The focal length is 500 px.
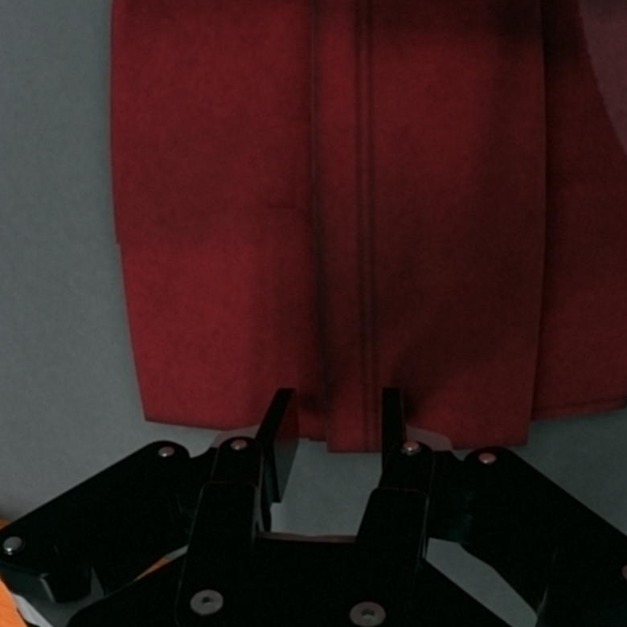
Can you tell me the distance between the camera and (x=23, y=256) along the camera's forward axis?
19.5cm

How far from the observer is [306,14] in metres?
0.144

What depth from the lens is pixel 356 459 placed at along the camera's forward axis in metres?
0.201

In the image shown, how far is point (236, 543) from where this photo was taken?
84 mm

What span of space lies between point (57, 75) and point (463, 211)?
167 millimetres

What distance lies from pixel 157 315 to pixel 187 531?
8.6 cm

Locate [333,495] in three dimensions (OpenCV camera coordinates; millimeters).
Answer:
(7, 79, 208)

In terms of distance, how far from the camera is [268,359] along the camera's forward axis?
17.9 cm

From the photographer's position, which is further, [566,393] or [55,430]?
[55,430]

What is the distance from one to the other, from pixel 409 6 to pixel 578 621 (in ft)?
0.548

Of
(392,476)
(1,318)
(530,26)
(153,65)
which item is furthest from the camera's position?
(1,318)

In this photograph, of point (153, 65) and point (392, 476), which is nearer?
point (392, 476)

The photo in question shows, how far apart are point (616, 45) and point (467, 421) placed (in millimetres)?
148

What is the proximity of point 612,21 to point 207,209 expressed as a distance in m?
0.159

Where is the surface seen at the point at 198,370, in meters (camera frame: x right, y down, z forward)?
(-0.044, 0.022, 0.186)

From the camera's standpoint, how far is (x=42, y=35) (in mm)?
166

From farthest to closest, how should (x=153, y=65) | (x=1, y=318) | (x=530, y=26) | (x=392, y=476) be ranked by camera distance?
1. (x=1, y=318)
2. (x=153, y=65)
3. (x=530, y=26)
4. (x=392, y=476)

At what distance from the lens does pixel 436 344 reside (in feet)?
0.535

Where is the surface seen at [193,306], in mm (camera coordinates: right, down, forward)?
(-44, -2, 179)

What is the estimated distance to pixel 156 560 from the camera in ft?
0.380

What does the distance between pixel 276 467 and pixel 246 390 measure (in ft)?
0.173

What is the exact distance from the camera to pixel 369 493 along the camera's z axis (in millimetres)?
206

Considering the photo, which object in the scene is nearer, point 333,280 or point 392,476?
point 392,476
